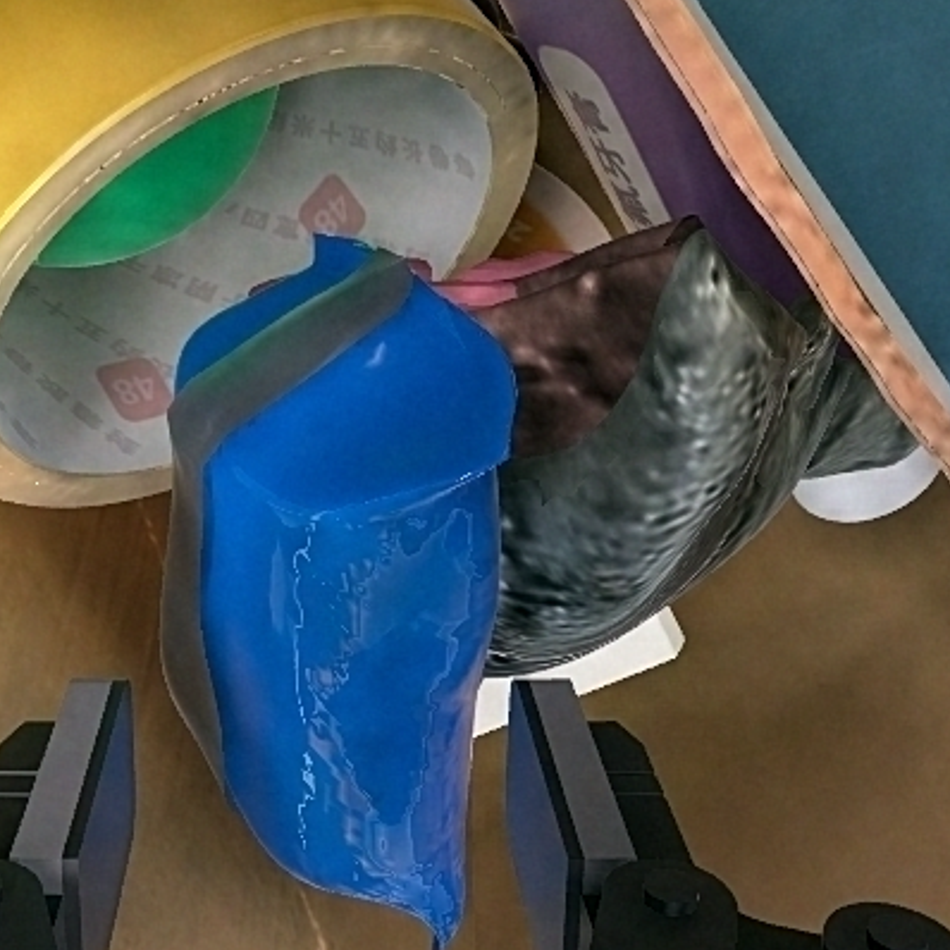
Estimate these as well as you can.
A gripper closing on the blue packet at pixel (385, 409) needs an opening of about 4.6cm.
